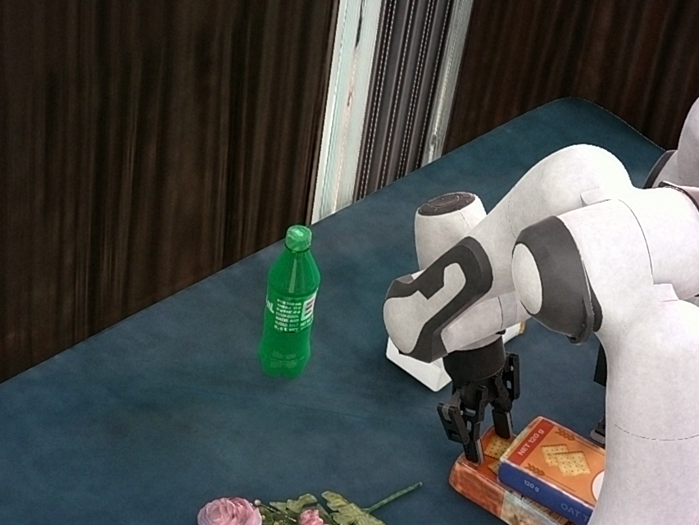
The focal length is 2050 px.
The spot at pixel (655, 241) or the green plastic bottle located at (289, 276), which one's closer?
The spot at pixel (655, 241)
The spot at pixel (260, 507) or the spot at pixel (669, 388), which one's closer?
The spot at pixel (669, 388)
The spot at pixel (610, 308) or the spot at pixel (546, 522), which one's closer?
The spot at pixel (610, 308)
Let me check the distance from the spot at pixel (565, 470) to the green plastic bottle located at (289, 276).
~1.4 ft
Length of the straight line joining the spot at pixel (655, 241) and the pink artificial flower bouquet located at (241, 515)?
~2.4 ft
